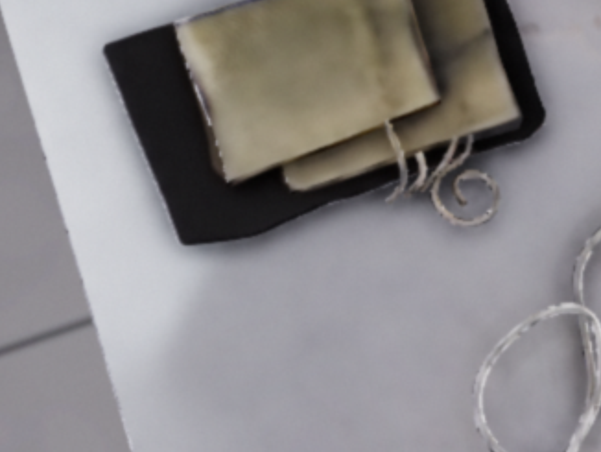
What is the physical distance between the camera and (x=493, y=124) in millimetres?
1165

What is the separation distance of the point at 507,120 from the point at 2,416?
3.263ft

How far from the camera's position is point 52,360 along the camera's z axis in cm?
212.2

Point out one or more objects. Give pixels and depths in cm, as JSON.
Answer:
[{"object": "whitish-grey cable", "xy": [598, 384], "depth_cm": 112.2}, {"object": "beige pouches", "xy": [282, 54], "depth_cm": 117.5}, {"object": "beige pouch", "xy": [452, 2], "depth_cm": 118.5}, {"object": "black rectangular slab", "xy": [181, 163], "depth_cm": 117.5}]

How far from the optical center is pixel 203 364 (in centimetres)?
115.2

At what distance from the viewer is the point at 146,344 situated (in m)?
1.16

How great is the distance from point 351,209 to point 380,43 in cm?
6.2

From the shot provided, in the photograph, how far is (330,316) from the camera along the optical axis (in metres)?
1.16

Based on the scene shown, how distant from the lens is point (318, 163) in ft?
3.83

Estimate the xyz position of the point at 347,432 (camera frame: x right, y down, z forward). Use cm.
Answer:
(1.7, 7.3, 113.9)

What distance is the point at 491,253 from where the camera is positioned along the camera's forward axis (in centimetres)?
116.2

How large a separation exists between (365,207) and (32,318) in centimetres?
98.5

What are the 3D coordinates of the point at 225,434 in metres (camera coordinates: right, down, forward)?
(-0.026, 0.074, 1.141)

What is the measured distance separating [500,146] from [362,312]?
0.08 meters

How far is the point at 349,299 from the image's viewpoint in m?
1.16
